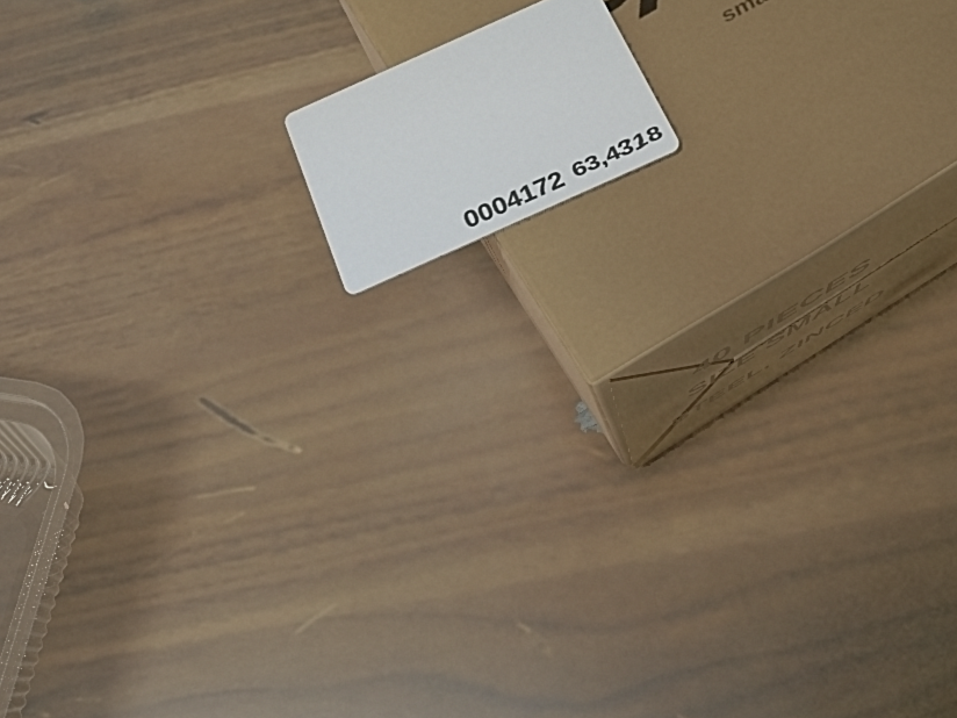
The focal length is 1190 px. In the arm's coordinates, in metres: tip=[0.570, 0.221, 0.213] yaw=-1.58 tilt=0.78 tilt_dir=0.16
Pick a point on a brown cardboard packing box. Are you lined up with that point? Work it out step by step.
Brown cardboard packing box: at (709, 266)
Going straight down, the gripper lands at: (608, 709)
Gap right in the image ≈ 0.033 m
Gap up in the image ≈ 0.092 m
Image right, in the arm's axes = (cos(yaw), sin(yaw)) = (cos(-1.58), sin(-1.58)) = (-0.009, -1.000)
Image up, in the arm's axes = (-sin(yaw), cos(yaw)) = (1.000, -0.009)
Move = gap right · image right + gap up · image up = 0.033 · (-0.009, -1.000) + 0.092 · (1.000, -0.009) = (0.092, -0.034) m
Goal = tip + move = (0.570, 0.221) + (0.092, -0.034) = (0.662, 0.187) m
Distance to move = √(0.092² + (-0.034)²) = 0.098 m
Lined up (within 0.02 m)? 0.098 ≥ 0.02, so no
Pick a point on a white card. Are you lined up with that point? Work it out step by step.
White card: at (429, 129)
Going straight down, the gripper lands at: (608, 709)
Gap right in the image ≈ -0.033 m
Gap up in the image ≈ 0.132 m
Image right, in the arm's axes = (cos(yaw), sin(yaw)) = (cos(-1.58), sin(-1.58)) = (-0.009, -1.000)
Image up, in the arm's axes = (-sin(yaw), cos(yaw)) = (1.000, -0.009)
Move = gap right · image right + gap up · image up = -0.033 · (-0.009, -1.000) + 0.132 · (1.000, -0.009) = (0.132, 0.032) m
Goal = tip + move = (0.570, 0.221) + (0.132, 0.032) = (0.702, 0.253) m
Distance to move = √(0.132² + 0.032²) = 0.136 m
Lined up (within 0.02 m)? 0.136 ≥ 0.02, so no
